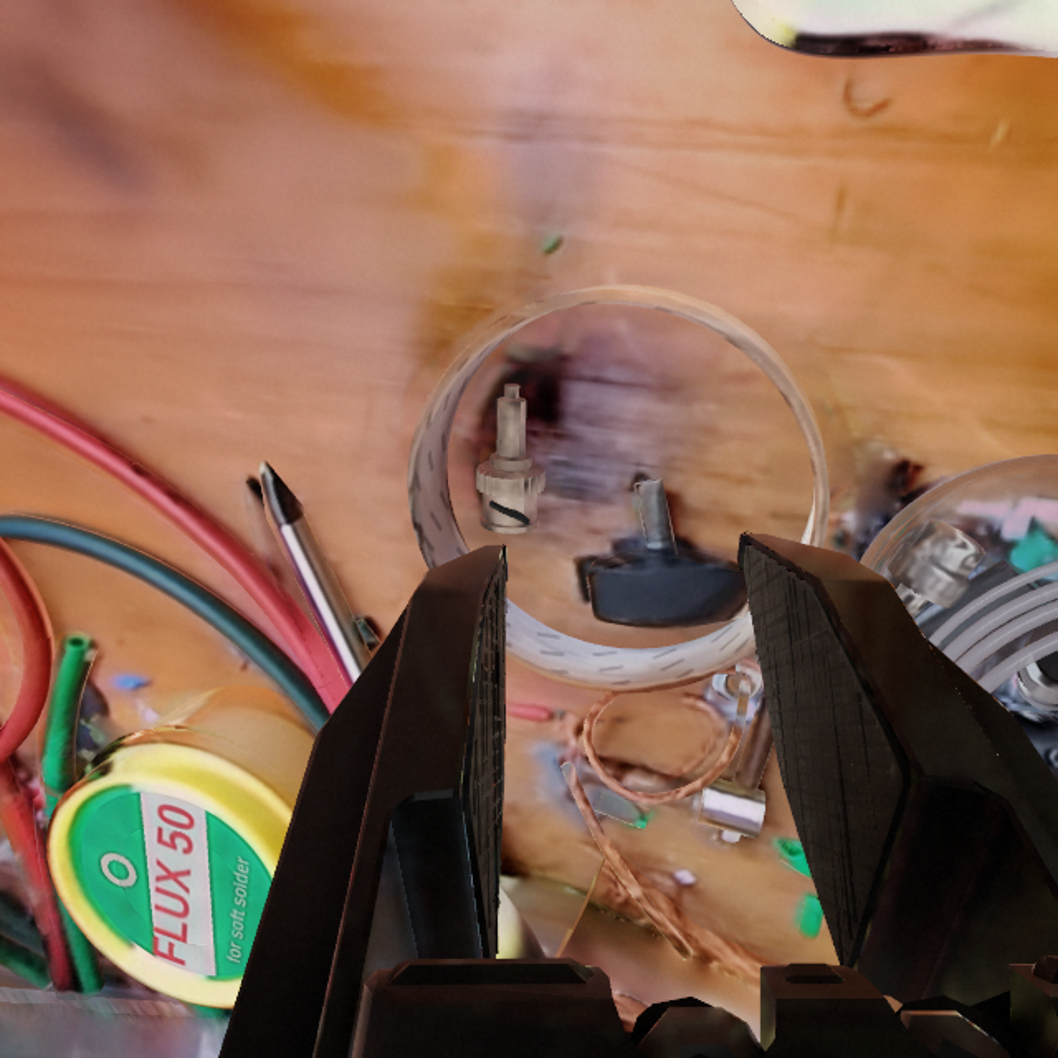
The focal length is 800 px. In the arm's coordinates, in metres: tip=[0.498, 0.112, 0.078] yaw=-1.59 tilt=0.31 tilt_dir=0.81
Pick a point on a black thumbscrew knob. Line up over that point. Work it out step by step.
Black thumbscrew knob: pixel (662, 574)
Spot straight below the gripper: (674, 423)
Gap right in the image ≈ 0.000 m
Gap up in the image ≈ -0.029 m
Image right, in the arm's axes = (cos(yaw), sin(yaw)) = (cos(-1.59), sin(-1.59)) = (-0.019, -1.000)
Image up, in the arm's axes = (-sin(yaw), cos(yaw)) = (1.000, -0.019)
Move = gap right × image right + gap up × image up = 0.000 × (-0.019, -1.000) + (-0.029) × (1.000, -0.019) = (-0.029, 0.001) m
New position = tip + move = (0.498, 0.112) + (-0.029, 0.001) = (0.469, 0.113) m
Length of the move = √((-0.029)² + 0.001²) = 0.029 m
Already lined up (within 0.02 m)? 0.029 ≥ 0.02, so no
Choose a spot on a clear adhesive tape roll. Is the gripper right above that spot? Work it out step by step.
Clear adhesive tape roll: pixel (430, 509)
Spot straight below the gripper: (674, 423)
Gap right in the image ≈ -0.051 m
Gap up in the image ≈ -0.018 m
Image right, in the arm's axes = (cos(yaw), sin(yaw)) = (cos(-1.59), sin(-1.59)) = (-0.019, -1.000)
Image up, in the arm's axes = (-sin(yaw), cos(yaw)) = (1.000, -0.019)
Move = gap right × image right + gap up × image up = -0.051 × (-0.019, -1.000) + (-0.018) × (1.000, -0.019) = (-0.017, 0.051) m
New position = tip + move = (0.498, 0.112) + (-0.017, 0.051) = (0.481, 0.163) m
Length of the move = √((-0.017)² + 0.051²) = 0.054 m
Lined up (within 0.02 m)? 0.054 ≥ 0.02, so no
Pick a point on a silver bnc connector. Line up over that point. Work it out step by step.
Silver bnc connector: pixel (513, 513)
Spot straight below the gripper: (674, 423)
Gap right in the image ≈ -0.032 m
Gap up in the image ≈ -0.018 m
Image right, in the arm's axes = (cos(yaw), sin(yaw)) = (cos(-1.59), sin(-1.59)) = (-0.019, -1.000)
Image up, in the arm's axes = (-sin(yaw), cos(yaw)) = (1.000, -0.019)
Move = gap right × image right + gap up × image up = -0.032 × (-0.019, -1.000) + (-0.018) × (1.000, -0.019) = (-0.017, 0.032) m
New position = tip + move = (0.498, 0.112) + (-0.017, 0.032) = (0.481, 0.144) m
Length of the move = √((-0.017)² + 0.032²) = 0.036 m
Already lined up (within 0.02 m)? 0.036 ≥ 0.02, so no
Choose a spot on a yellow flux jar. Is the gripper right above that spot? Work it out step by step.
Yellow flux jar: pixel (230, 731)
Spot straight below the gripper: (674, 423)
Gap right in the image ≈ -0.104 m
Gap up in the image ≈ -0.075 m
Image right, in the arm's axes = (cos(yaw), sin(yaw)) = (cos(-1.59), sin(-1.59)) = (-0.019, -1.000)
Image up, in the arm's axes = (-sin(yaw), cos(yaw)) = (1.000, -0.019)
Move = gap right × image right + gap up × image up = -0.104 × (-0.019, -1.000) + (-0.075) × (1.000, -0.019) = (-0.073, 0.105) m
New position = tip + move = (0.498, 0.112) + (-0.073, 0.105) = (0.425, 0.217) m
Length of the move = √((-0.073)² + 0.105²) = 0.128 m
Lined up (within 0.02 m)? 0.128 ≥ 0.02, so no
